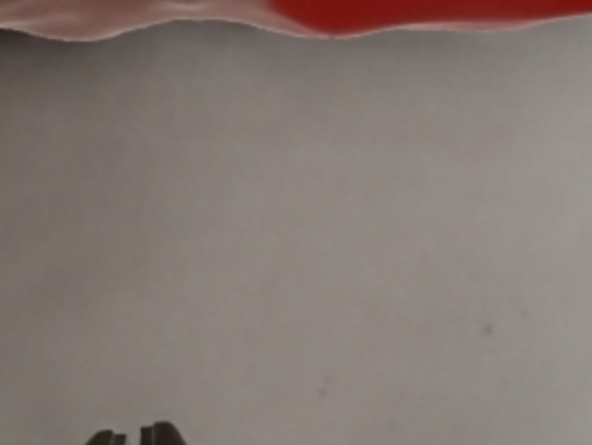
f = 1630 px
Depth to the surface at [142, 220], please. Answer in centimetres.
The camera is 21.5 centimeters from the surface at [142, 220].
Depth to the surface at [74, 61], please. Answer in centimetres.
The camera is 21.8 centimeters from the surface at [74, 61].
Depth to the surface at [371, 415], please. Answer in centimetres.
The camera is 21.5 centimeters from the surface at [371, 415].
